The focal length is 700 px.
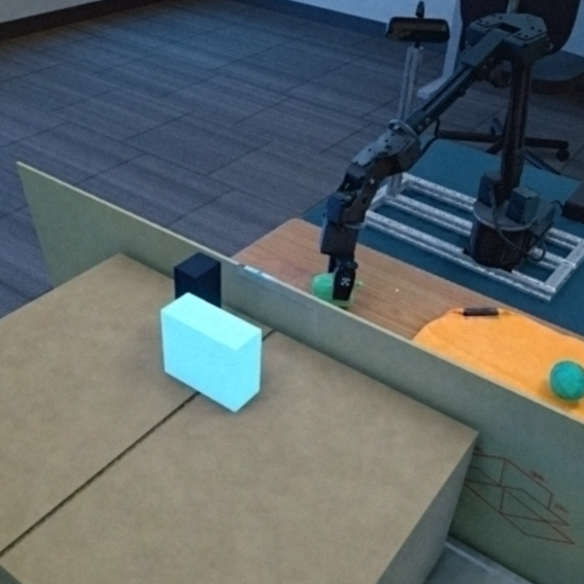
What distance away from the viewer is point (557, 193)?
4.630ft

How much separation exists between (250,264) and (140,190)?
1873 millimetres

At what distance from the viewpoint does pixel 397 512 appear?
603mm

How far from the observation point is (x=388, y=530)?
588 millimetres

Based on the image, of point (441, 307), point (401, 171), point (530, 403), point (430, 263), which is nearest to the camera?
point (530, 403)

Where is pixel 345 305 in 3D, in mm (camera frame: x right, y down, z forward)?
(75, 19, 979)

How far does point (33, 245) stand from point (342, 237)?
1811 mm

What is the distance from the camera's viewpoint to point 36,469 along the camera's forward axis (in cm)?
61.9

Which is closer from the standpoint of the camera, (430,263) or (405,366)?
(405,366)

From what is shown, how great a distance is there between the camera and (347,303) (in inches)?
38.35

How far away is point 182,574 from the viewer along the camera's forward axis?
0.545 m

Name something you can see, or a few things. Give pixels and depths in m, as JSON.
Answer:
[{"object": "pale blue box", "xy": [216, 367], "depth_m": 0.671}]

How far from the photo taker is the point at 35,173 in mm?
938

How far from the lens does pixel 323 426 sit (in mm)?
680

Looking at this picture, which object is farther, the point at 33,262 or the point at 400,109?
the point at 33,262

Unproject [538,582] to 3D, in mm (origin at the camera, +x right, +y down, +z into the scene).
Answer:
(272, 321, 772)

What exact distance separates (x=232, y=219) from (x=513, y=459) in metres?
2.084

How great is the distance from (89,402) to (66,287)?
7.90 inches
